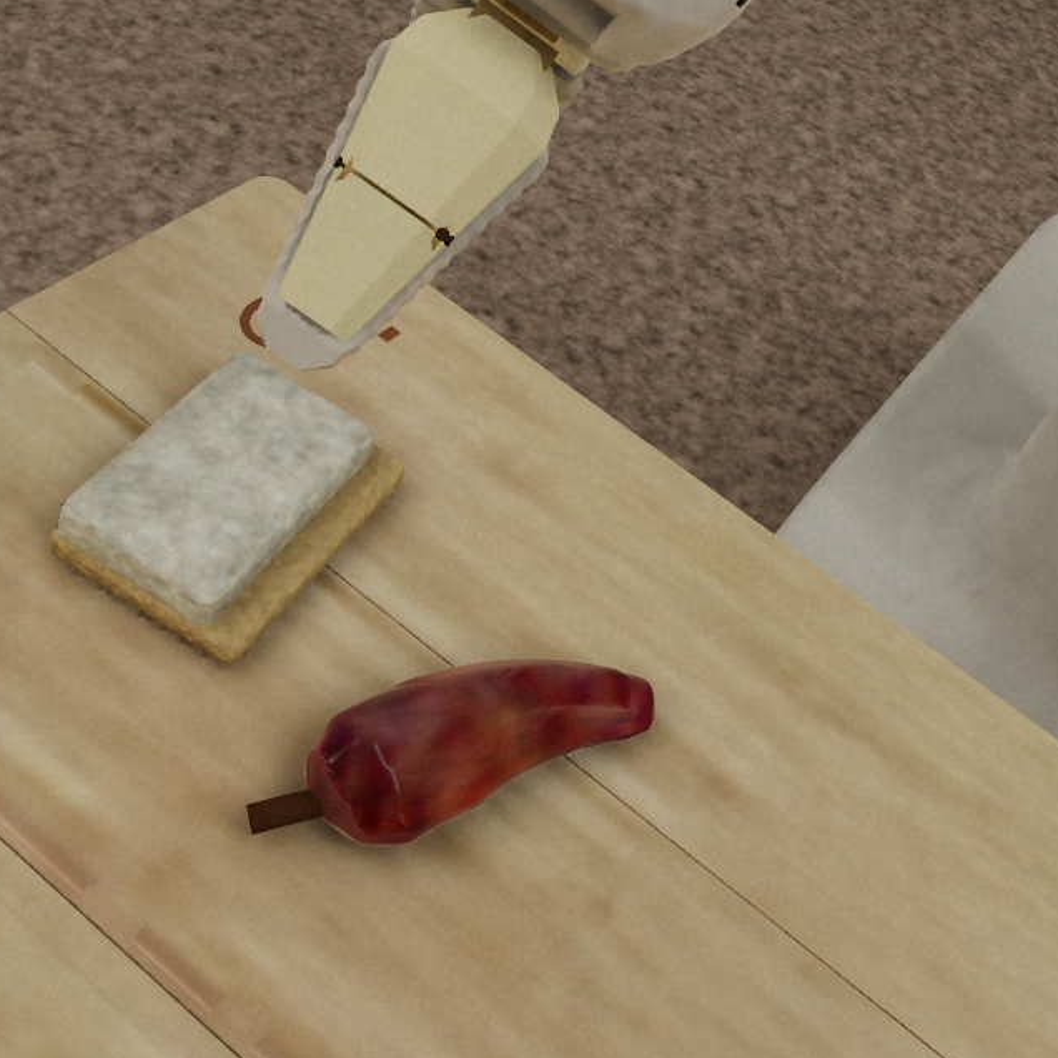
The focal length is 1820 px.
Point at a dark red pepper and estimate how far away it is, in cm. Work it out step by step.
Location: (479, 709)
Opposite edges: (251, 834), (607, 667)
Apparent size = sqrt((607 - 251)^2 + (834 - 667)^2) = 393 px
Real size ≈ 13.6 cm
Depth = focal length * real size / apparent size = 1820 * 13.6 / 393 = 63.0 cm
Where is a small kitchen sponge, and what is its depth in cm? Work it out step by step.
Location: (260, 474)
Opposite edges: (146, 429), (310, 580)
Apparent size = sqrt((310 - 146)^2 + (580 - 429)^2) = 223 px
Real size ≈ 7.9 cm
Depth = focal length * real size / apparent size = 1820 * 7.9 / 223 = 64.5 cm
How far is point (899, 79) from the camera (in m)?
1.945
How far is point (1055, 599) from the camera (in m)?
0.923
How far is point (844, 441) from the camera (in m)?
1.490
